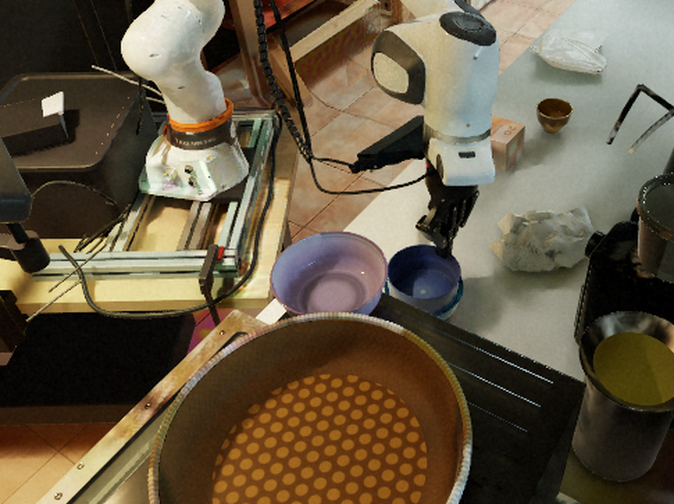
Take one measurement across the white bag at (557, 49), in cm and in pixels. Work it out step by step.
True size ≈ 15.7 cm
Edges: (529, 48), (597, 52)
Apparent size = sqrt((597 - 529)^2 + (52 - 48)^2) = 68 px
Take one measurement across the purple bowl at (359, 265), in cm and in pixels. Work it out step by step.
True size ≈ 11.7 cm
Edges: (269, 275), (387, 271)
Apparent size = sqrt((387 - 269)^2 + (275 - 271)^2) = 118 px
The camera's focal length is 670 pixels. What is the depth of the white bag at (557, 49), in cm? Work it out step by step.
Distance from the camera = focal length * true size / apparent size = 670 * 15.7 / 68 = 154.7 cm
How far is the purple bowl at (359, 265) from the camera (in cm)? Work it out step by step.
Distance from the camera = focal length * true size / apparent size = 670 * 11.7 / 118 = 66.4 cm
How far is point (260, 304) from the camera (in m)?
1.262
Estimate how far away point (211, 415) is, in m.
0.583
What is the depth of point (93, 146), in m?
1.280
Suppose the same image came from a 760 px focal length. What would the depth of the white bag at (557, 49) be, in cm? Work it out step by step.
Distance from the camera = focal length * true size / apparent size = 760 * 15.7 / 68 = 175.5 cm
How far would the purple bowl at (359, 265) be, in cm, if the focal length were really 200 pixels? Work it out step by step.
Distance from the camera = focal length * true size / apparent size = 200 * 11.7 / 118 = 19.8 cm
